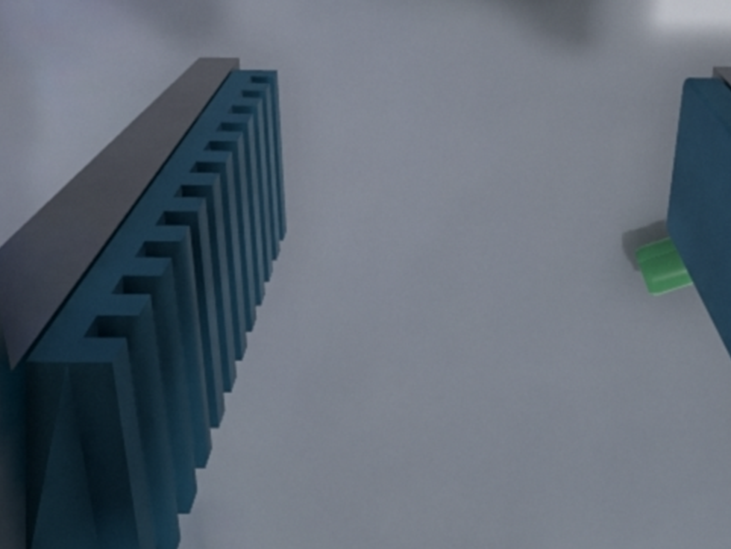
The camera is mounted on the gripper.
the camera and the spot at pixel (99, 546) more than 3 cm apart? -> Yes
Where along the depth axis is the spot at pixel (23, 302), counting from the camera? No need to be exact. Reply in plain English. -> The estimated depth of the spot at pixel (23, 302) from the camera is 5 cm.
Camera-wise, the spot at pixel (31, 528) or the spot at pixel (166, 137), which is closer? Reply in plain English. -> Of the spot at pixel (31, 528) and the spot at pixel (166, 137), the camera is closer to the spot at pixel (31, 528).
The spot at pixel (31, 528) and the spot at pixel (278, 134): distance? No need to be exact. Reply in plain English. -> As the crow flies, the spot at pixel (31, 528) to the spot at pixel (278, 134) is 5 cm.
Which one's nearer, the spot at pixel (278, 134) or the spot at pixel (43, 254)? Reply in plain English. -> Of the spot at pixel (278, 134) and the spot at pixel (43, 254), the shallower in depth is the spot at pixel (43, 254).
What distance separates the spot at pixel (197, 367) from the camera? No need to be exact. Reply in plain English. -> The estimated depth of the spot at pixel (197, 367) from the camera is 6 cm.
